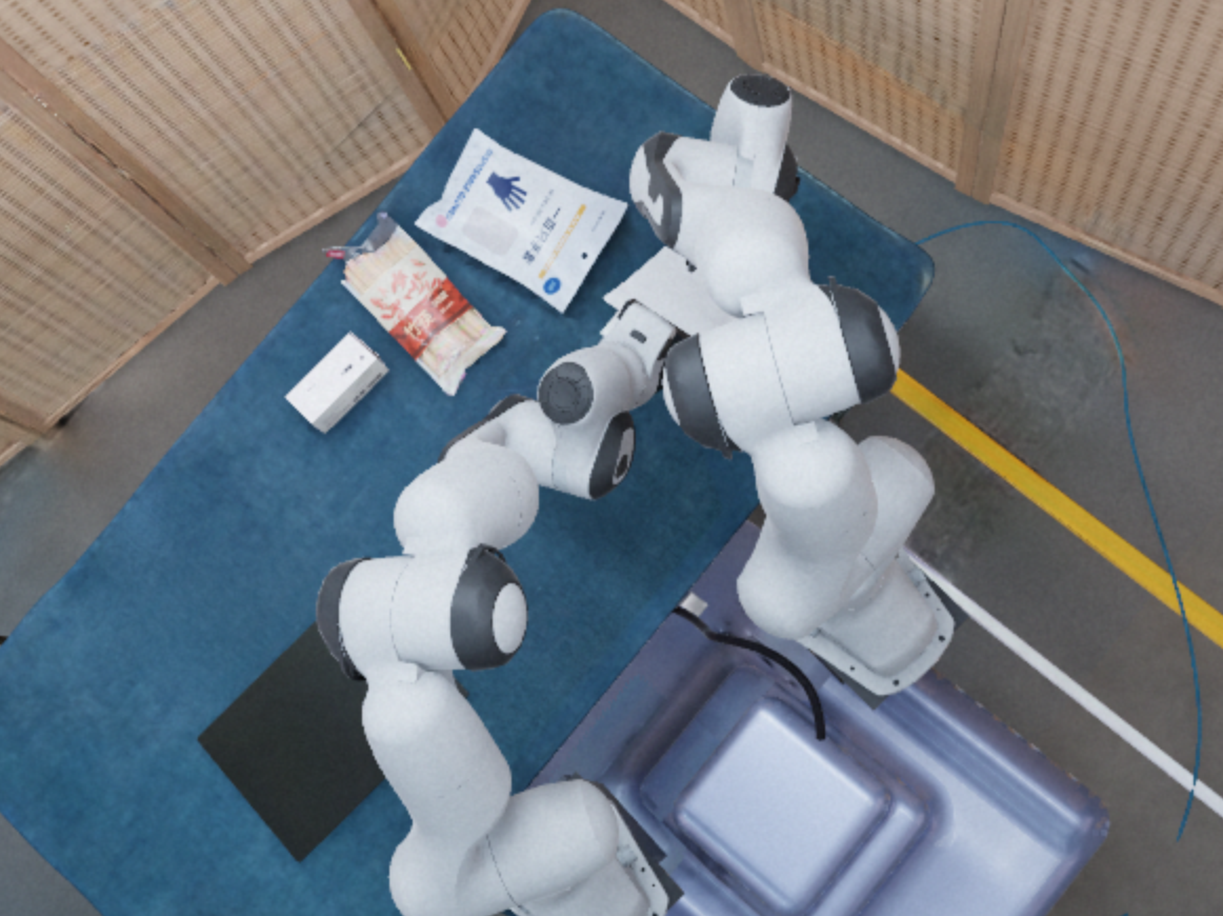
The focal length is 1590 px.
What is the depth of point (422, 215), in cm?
225.2
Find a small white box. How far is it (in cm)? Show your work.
Pixel: (318, 386)
Edge pixels: (303, 416), (370, 349)
Apparent span = √((370 - 303)² + (416 - 349)²) = 95 px
True span ≈ 13.1 cm
Depth = focal length · true span / apparent span = 1590 · 13.1 / 95 = 219.3 cm
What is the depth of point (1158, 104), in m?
2.284
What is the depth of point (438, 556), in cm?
155.7
